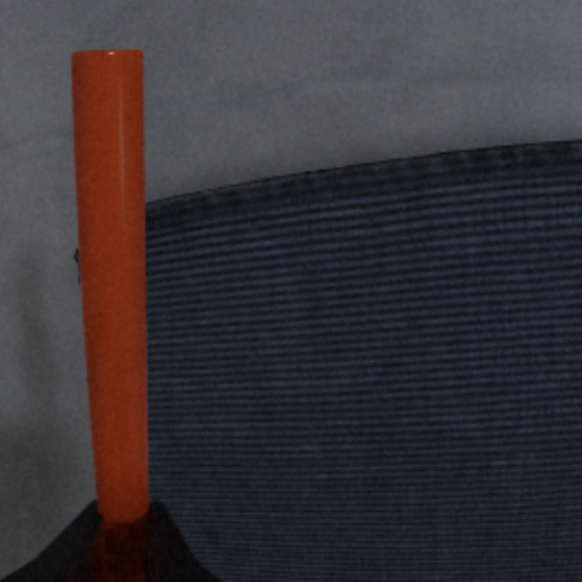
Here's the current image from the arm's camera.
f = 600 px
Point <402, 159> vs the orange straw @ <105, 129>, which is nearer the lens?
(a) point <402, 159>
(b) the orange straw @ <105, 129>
b
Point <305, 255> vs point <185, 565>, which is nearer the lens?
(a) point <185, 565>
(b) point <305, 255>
a
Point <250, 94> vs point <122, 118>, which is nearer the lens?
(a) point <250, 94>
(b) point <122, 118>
b
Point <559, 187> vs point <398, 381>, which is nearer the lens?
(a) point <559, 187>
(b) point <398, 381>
a
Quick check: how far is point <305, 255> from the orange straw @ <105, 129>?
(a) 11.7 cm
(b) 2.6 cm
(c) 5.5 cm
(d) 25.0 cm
a
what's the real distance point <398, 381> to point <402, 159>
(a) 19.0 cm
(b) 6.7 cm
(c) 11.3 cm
b
